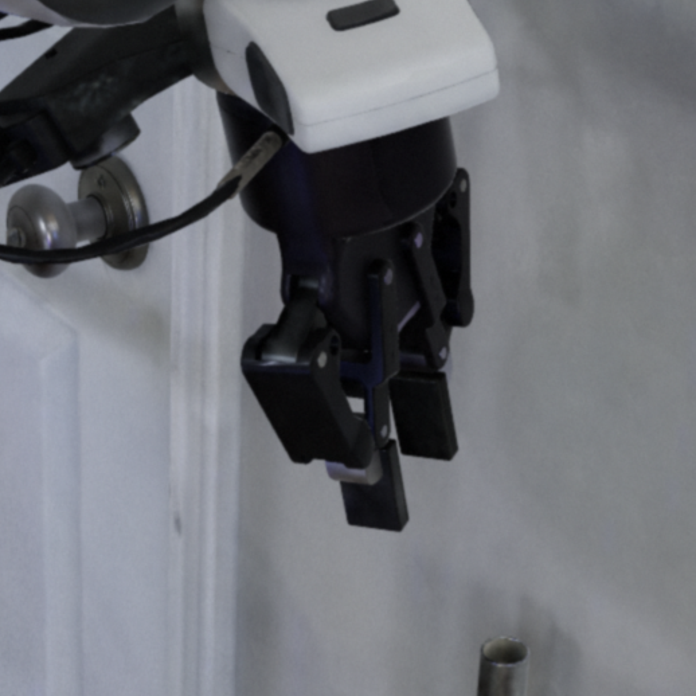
- Depth to the surface at (610, 540), please. Answer in centimetres.
- 101.5 cm
- Let me check the distance from the surface at (121, 536) to the surface at (578, 685). Answer in centimetres.
- 43.0 cm
- From this vantage point, how far off is the surface at (405, 531), in centimetres?
- 114.6 cm
- In terms of depth, which comes first from the camera: the surface at (578, 685) or the surface at (174, 54)?
- the surface at (174, 54)
- the camera and the surface at (364, 673) less than 300 cm apart?
- yes
- From the camera, how far is the surface at (121, 536), in centimetres?
- 141.6 cm
